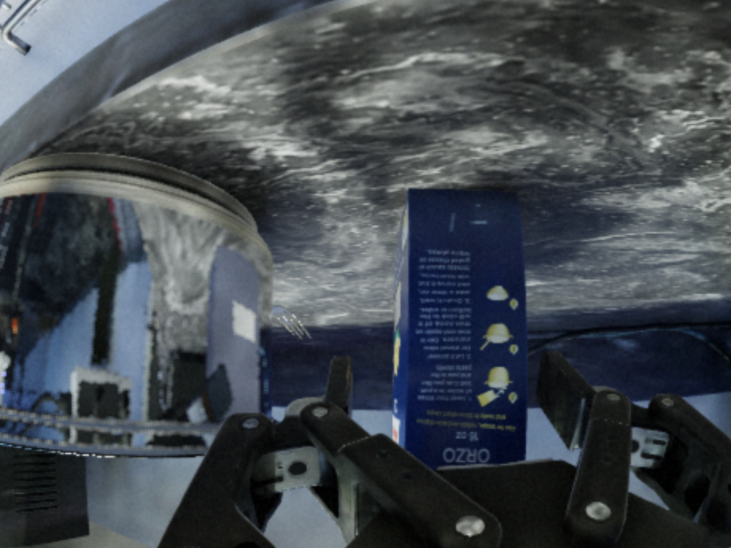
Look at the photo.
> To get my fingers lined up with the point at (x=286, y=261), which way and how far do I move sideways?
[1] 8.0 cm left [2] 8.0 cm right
[1] 8.0 cm left
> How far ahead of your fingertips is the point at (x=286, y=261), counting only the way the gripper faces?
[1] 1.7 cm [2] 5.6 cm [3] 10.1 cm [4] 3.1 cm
[3] 10.1 cm
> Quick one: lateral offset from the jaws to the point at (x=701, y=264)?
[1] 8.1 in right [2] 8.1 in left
[1] 8.1 in right
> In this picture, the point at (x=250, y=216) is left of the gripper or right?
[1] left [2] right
[1] left
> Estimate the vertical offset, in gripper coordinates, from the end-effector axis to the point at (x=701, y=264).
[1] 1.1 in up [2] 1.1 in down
[1] 1.1 in up
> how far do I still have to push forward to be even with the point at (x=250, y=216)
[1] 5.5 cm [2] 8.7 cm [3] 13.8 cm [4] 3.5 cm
[4] 3.5 cm
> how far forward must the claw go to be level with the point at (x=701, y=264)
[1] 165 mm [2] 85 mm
[2] 85 mm
